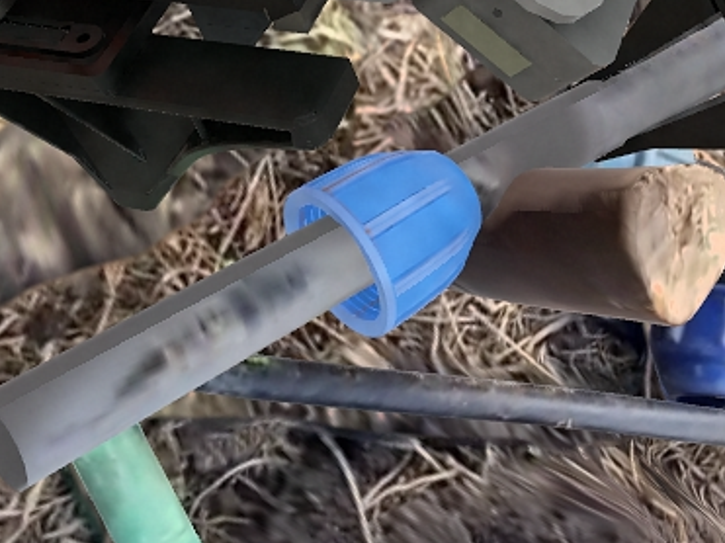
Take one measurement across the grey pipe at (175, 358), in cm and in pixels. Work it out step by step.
Actual size ≈ 2.6 cm
Opposite edges: (148, 308), (192, 390)
Apparent size = √((192 - 148)² + (390 - 308)²) = 93 px
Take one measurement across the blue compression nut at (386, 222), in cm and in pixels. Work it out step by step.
Actual size ≈ 5.2 cm
Opposite edges: (352, 160), (430, 300)
Apparent size = √((430 - 352)² + (300 - 160)²) = 160 px
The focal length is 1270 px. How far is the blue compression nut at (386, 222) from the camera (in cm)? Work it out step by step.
Depth = focal length · actual size / apparent size = 1270 · 5.2 / 160 = 41.3 cm
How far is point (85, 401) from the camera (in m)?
0.32
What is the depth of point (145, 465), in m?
0.46
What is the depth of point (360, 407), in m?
0.51
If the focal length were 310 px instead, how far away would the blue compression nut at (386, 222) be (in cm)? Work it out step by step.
Depth = focal length · actual size / apparent size = 310 · 5.2 / 160 = 10.1 cm
